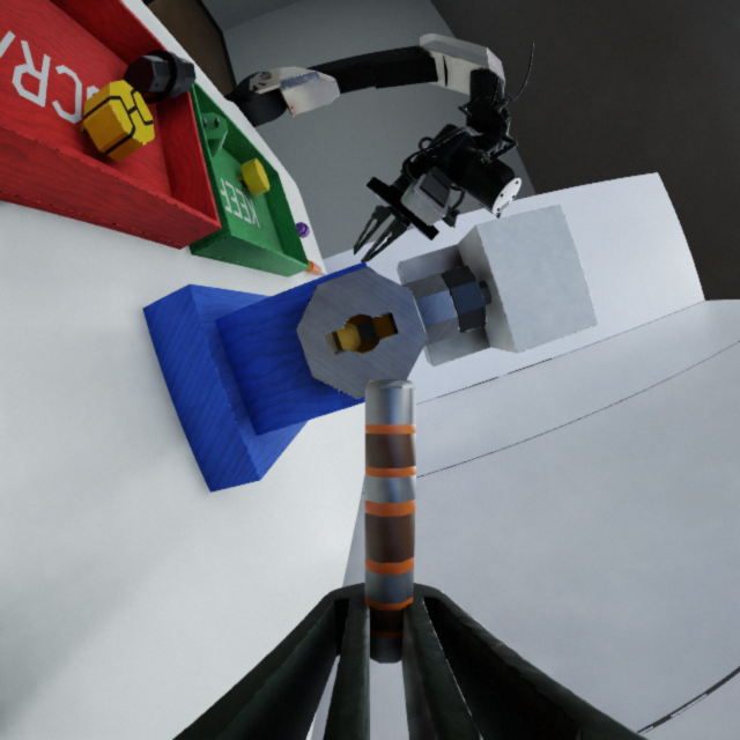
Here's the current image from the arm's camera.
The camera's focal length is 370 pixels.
**Question:** Please tell me the depth of the black faceted cylinder at (152, 71) as seen from the camera.
**Answer:** approximately 14.1 cm

**Question:** Please tell me the depth of the plain yellow cap at (251, 170) as seen from the camera.
**Answer:** approximately 34.0 cm

**Question:** Please tell me the depth of the long grey fixture at (335, 343) as seen from the camera.
**Answer:** approximately 15.1 cm

**Question:** Please tell me the depth of the surface at (113, 243) as seen from the camera.
**Answer:** approximately 14.2 cm

**Question:** Please tell me the depth of the patterned yellow cap at (111, 109) as seen from the camera.
**Answer:** approximately 10.6 cm

**Question:** Please tell me the depth of the pin at (382, 556) as seen from the camera.
**Answer:** approximately 5.3 cm

**Question:** Estimate the distance between the camera and the surface at (300, 676).
**Answer:** approximately 3.5 cm

**Question:** i need the depth for the surface at (309, 331)
**Answer:** approximately 13.0 cm

